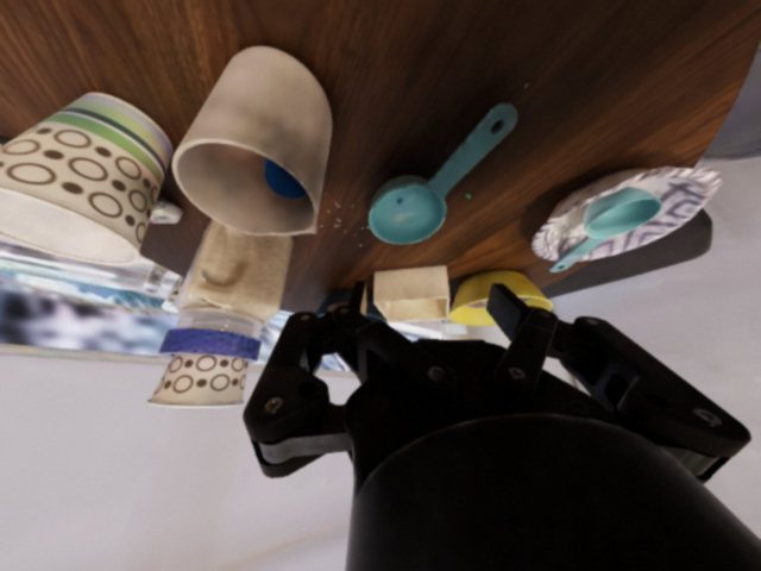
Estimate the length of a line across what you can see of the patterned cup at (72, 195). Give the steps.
True size ≈ 13.1 cm
Edge pixels: (54, 254), (104, 94)
Apparent size = √((104 − 54)² + (254 − 94)²) = 168 px
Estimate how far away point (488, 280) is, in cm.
40.5
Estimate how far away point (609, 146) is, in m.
0.213
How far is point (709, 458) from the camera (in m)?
0.065
